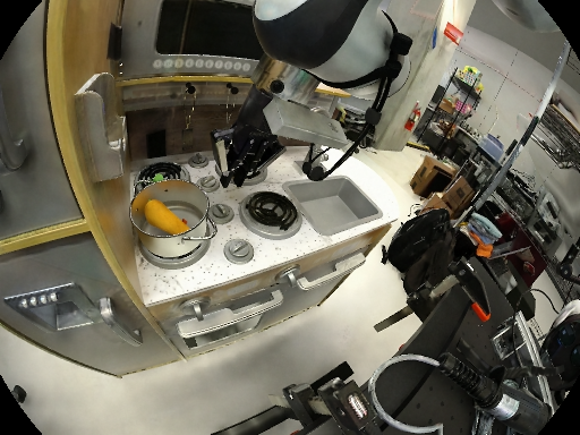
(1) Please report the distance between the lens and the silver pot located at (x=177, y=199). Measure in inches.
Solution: Approximately 15 inches.
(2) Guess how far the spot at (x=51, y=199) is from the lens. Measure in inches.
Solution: Approximately 4 inches.
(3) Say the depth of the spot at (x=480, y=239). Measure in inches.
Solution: Approximately 35 inches.
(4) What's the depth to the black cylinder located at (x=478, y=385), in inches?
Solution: Approximately 5 inches.
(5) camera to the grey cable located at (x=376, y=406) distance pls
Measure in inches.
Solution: Approximately 4 inches.
